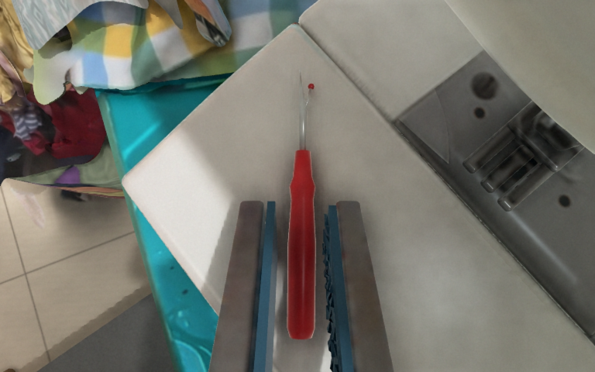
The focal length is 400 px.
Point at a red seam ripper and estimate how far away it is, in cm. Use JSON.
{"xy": [297, 245], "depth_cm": 11.4}
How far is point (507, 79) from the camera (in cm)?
12.7
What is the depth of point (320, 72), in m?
0.129
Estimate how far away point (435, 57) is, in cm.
12.9
